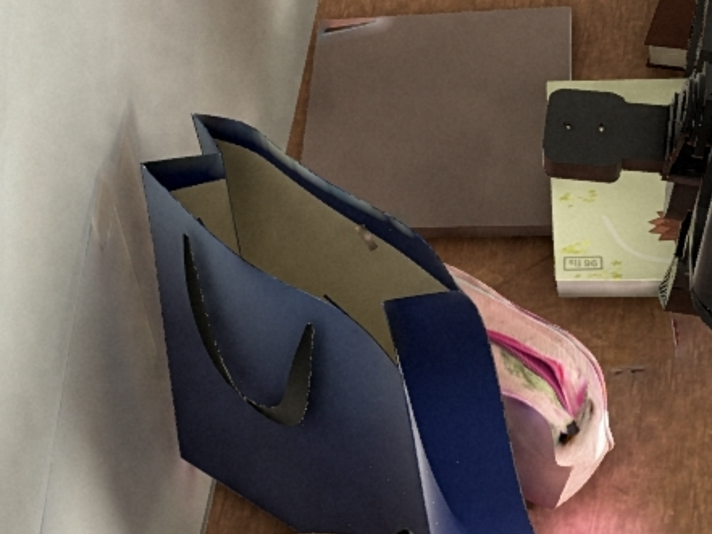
depth excess of the surface at (423, 0) over the surface at (125, 515)	39 cm
sensor-to-surface at (280, 428) distance	144 cm
distance from camera to the surface at (129, 436)	148 cm
the surface at (49, 363) z distance from camera	133 cm
